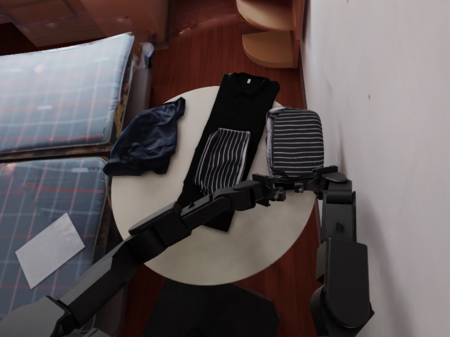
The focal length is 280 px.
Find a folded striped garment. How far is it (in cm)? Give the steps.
Position in the image: (228, 161)
Opposite edges: (201, 155), (244, 168)
Apparent size = √((244 - 201)² + (168 - 155)²) = 45 px
True size ≈ 17.5 cm
Depth = focal length · true size / apparent size = 280 · 17.5 / 45 = 108.9 cm
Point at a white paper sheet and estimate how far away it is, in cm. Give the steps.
Position in the image: (43, 263)
Opposite edges: (22, 270), (75, 229)
Apparent size = √((75 - 22)² + (270 - 229)²) = 67 px
True size ≈ 29.8 cm
Depth = focal length · true size / apparent size = 280 · 29.8 / 67 = 124.5 cm
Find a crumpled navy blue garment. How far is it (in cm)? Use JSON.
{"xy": [136, 152], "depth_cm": 111.1}
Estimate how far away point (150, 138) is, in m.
1.153
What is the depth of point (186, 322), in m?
1.362
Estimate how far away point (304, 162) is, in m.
0.954
